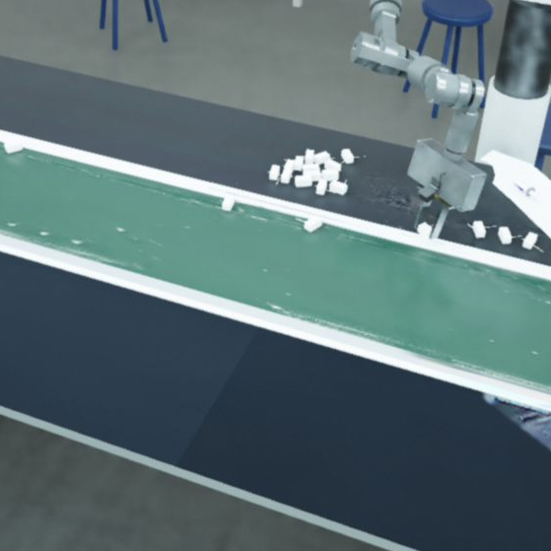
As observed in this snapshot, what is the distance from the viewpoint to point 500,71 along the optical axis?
2.18m

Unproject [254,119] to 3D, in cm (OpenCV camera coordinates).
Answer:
(-5.5, -41.3, 230.9)

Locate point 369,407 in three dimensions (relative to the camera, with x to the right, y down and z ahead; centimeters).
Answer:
(16.6, 23.4, 156.2)

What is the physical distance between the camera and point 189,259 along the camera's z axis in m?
1.86

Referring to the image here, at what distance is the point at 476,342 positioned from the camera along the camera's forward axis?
169.0cm

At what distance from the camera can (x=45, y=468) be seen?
238.1cm

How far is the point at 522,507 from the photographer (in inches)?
55.51

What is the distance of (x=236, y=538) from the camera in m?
2.23

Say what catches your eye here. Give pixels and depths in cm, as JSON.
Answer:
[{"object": "white belt rail", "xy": [448, 247], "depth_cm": 190.6}, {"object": "flat white sheet", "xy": [544, 209], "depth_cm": 202.2}]

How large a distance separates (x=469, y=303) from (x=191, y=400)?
60.4 centimetres

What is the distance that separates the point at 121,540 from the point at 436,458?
1047 millimetres

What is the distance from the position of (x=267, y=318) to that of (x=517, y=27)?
971 mm

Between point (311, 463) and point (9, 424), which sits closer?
point (311, 463)

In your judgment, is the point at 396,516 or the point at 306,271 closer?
the point at 396,516

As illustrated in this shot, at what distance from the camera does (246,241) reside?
191.4 centimetres

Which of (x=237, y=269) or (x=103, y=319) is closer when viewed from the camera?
(x=103, y=319)

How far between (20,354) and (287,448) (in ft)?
1.77

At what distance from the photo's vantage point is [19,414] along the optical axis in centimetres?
155.0
